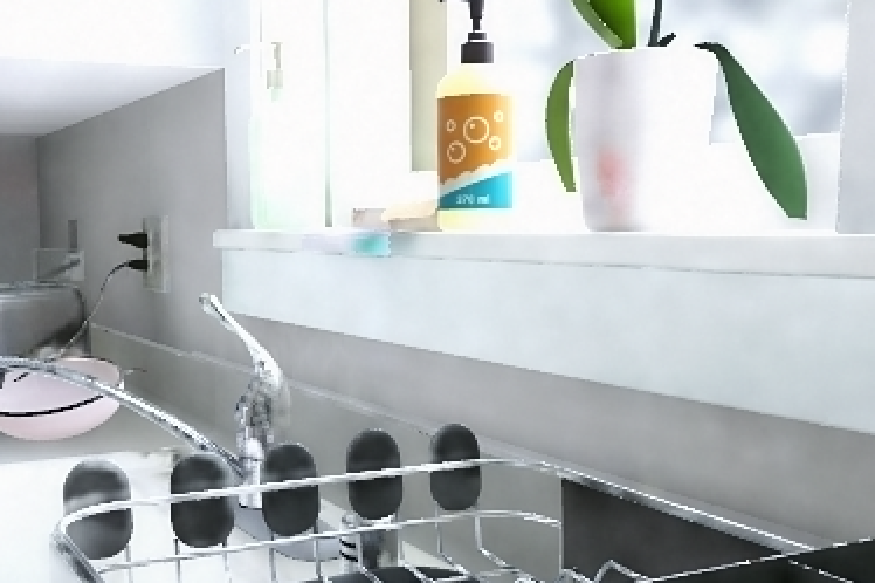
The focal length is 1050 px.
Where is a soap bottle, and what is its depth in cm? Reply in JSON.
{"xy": [473, 111], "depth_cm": 80.1}
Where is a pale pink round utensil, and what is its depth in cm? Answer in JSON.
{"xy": [59, 413], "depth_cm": 130.8}
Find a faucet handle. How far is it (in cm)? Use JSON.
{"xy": [267, 399], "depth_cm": 90.9}
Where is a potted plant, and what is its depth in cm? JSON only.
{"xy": [639, 153], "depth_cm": 64.4}
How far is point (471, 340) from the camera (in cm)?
82.0
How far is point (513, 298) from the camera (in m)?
0.768
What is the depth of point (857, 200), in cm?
51.6
